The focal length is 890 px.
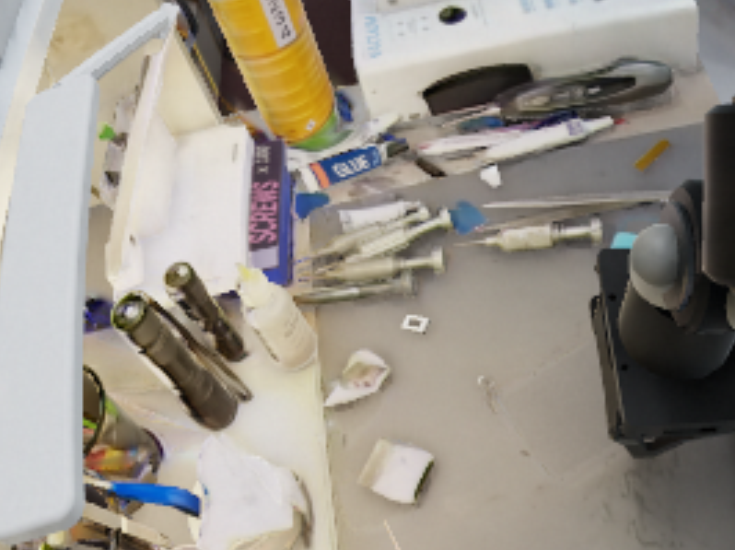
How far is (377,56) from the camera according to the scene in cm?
71.6

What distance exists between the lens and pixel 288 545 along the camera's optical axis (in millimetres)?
556

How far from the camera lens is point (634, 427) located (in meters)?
0.382

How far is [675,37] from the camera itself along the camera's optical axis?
27.09 inches

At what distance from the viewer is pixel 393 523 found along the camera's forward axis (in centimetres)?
55.2

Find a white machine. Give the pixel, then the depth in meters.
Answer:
(407, 26), 0.729 meters

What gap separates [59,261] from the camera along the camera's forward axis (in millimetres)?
334

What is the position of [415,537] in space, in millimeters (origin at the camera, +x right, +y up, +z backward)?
(28, -164, -542)

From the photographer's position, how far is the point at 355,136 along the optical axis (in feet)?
2.440

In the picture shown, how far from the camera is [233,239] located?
2.187ft

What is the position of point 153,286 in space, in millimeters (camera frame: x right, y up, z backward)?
(-162, -6, -662)
